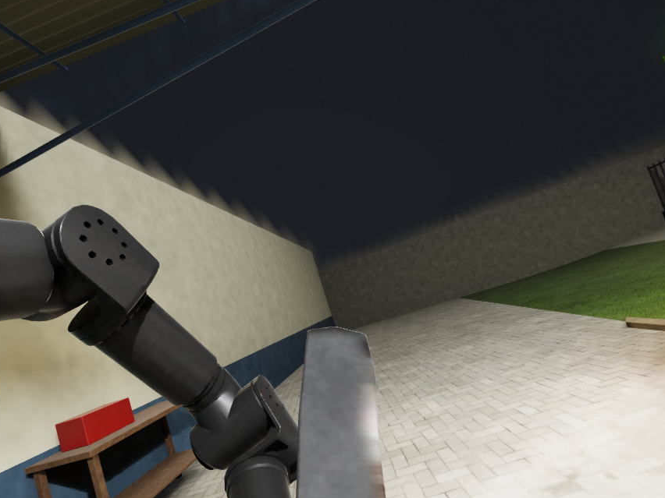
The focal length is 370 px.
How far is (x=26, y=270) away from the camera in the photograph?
31.9 cm

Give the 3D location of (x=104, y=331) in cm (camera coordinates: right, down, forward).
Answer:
(-25.7, 9.6, 38.9)

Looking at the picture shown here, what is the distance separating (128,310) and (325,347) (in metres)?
0.313

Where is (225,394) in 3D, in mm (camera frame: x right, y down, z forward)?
(-151, 207, 486)

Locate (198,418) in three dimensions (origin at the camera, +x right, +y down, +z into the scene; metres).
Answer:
(-0.187, 0.238, 0.476)

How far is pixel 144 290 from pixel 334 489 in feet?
1.193

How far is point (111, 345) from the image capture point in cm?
40.2

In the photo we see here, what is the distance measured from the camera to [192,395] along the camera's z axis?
45.6 centimetres

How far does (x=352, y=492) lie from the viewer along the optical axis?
3.85 inches

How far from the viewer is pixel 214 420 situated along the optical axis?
18.39 inches

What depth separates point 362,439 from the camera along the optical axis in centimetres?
11.2

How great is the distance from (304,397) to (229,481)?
0.402 meters

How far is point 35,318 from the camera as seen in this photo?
388mm

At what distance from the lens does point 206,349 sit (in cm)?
49.4

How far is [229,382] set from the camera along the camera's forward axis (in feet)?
1.648
